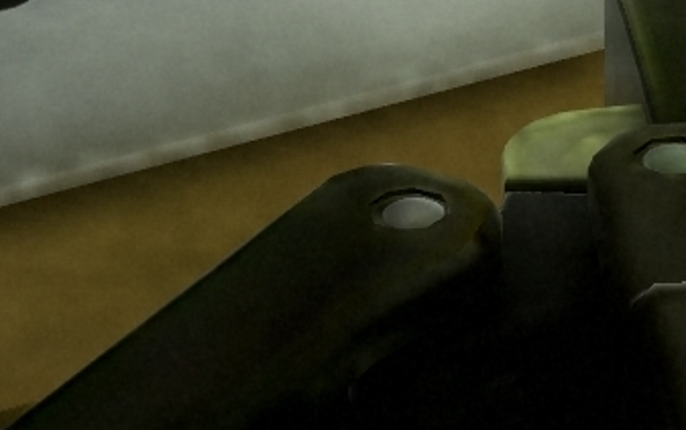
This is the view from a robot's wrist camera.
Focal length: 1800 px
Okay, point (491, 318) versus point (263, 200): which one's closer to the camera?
Point (491, 318)
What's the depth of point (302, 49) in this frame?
307 mm
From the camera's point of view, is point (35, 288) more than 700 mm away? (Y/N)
N
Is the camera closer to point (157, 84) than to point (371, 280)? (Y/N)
N
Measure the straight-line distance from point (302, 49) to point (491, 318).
191 mm
